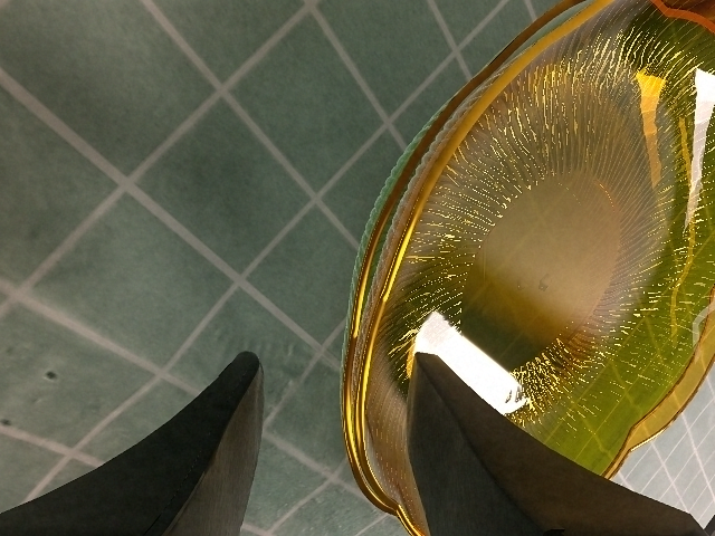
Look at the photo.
Where does the point at (6, 353) sit, left or right, with respect to the gripper?
=> With respect to the fingers, the point at (6, 353) is located on the left.
How far in front of the end effector tip, along its axis, is the point at (148, 246) in cm? A rough figure will do.
=> Along the gripper's pointing direction, the point at (148, 246) lies ahead of the fingertips by 3 cm.
side-to-side offset of the point at (148, 246) from fingertips
Answer in cm. A rough figure will do.
=> The lateral move that lines the hand up with the point at (148, 246) is 6 cm to the left.
Where's the point at (368, 145) relative to you, gripper frame, all three ways in cm? A rough figure will do.
=> From the current fingertip position, the point at (368, 145) is reached by moving 1 cm to the right, 5 cm up and 7 cm forward.
Tool frame: the point at (148, 246)'s up/down offset from the tool axis in cm? A rough figure will do.
=> Seen from the wrist camera, the point at (148, 246) sits off the gripper axis vertically, at 3 cm up.
